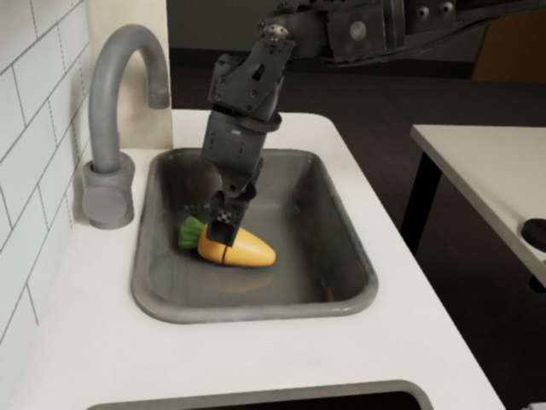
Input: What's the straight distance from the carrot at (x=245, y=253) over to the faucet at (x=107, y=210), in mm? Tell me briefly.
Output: About 126 mm apart.
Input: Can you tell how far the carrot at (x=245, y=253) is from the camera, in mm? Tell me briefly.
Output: Roughly 421 mm.
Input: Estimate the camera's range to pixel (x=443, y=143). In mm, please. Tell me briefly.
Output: About 878 mm from the camera.
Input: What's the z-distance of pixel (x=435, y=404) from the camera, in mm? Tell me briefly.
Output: 267 mm.
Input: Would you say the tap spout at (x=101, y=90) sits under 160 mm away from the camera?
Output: no
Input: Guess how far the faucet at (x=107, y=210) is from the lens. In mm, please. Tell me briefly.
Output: About 360 mm from the camera.
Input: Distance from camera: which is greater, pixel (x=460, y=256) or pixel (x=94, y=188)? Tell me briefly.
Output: My answer is pixel (x=460, y=256).
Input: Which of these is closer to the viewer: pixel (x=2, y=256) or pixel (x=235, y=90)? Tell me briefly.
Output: Looks like pixel (x=2, y=256).
